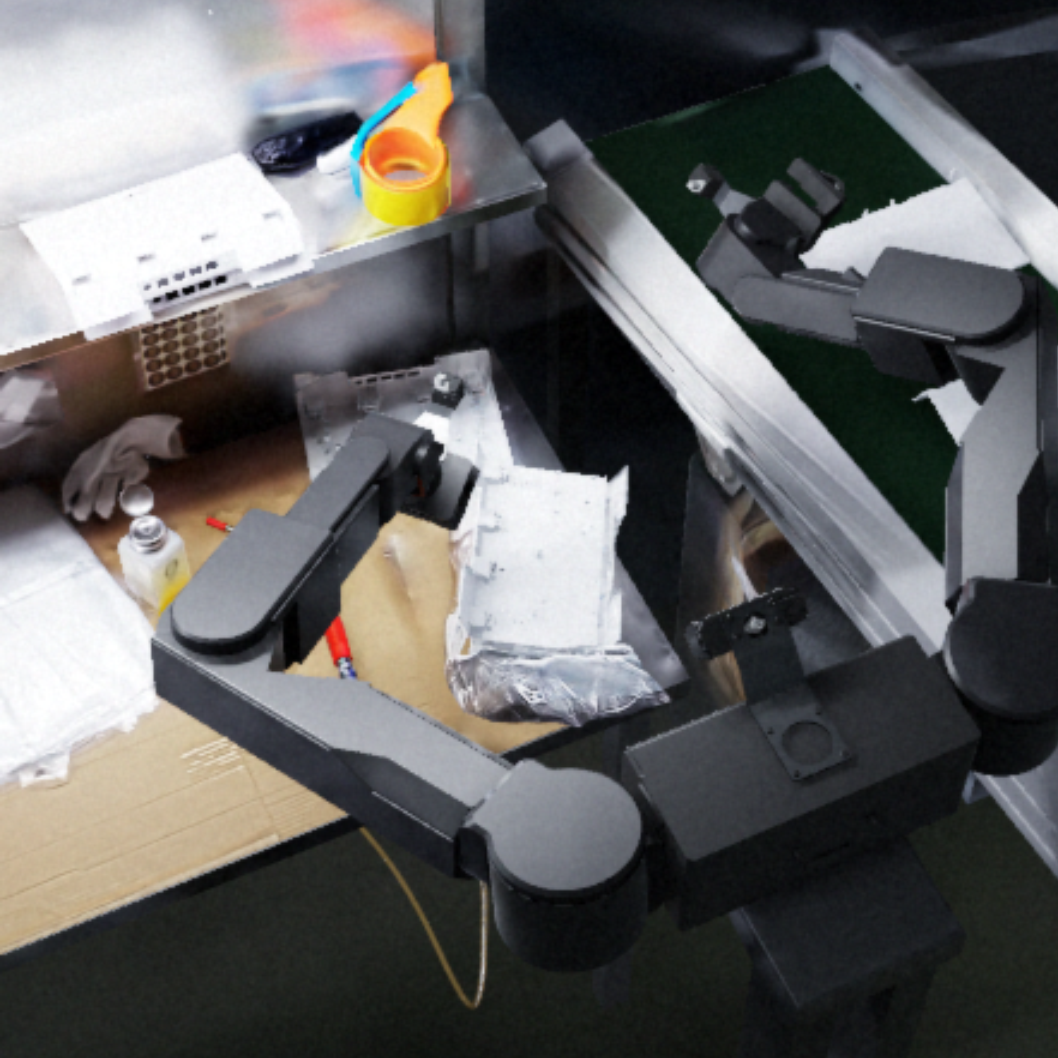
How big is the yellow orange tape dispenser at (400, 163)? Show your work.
Real size: about 14.0 cm
Opposite edges: (400, 91), (400, 224)
Size in the image = 224 - 91 = 133 px
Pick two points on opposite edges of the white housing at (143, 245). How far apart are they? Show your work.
Real size: about 22.6 cm
Opposite edges: (55, 275), (283, 199)
Size in the image = sqrt((283 - 55)^2 + (275 - 199)^2) = 240 px
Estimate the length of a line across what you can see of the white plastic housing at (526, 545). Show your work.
Real size: about 13.9 cm
Opposite edges: (472, 540), (601, 553)
Size in the image = sqrt((601 - 472)^2 + (553 - 540)^2) = 130 px
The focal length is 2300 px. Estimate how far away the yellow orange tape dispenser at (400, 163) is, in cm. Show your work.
Depth = focal length * real size / size in the image = 2300 * 14.0 / 133 = 242.1 cm
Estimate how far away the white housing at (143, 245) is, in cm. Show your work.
Depth = focal length * real size / size in the image = 2300 * 22.6 / 240 = 216.6 cm
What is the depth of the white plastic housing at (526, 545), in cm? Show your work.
Depth = focal length * real size / size in the image = 2300 * 13.9 / 130 = 245.9 cm
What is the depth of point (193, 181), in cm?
225.8
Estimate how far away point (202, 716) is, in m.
1.878
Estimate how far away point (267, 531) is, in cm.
194.4
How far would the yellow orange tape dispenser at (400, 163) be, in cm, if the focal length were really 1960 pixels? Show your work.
Depth = focal length * real size / size in the image = 1960 * 14.0 / 133 = 206.3 cm
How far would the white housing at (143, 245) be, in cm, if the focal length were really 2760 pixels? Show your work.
Depth = focal length * real size / size in the image = 2760 * 22.6 / 240 = 259.9 cm
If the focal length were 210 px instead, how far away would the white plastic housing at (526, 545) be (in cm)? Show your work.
Depth = focal length * real size / size in the image = 210 * 13.9 / 130 = 22.5 cm
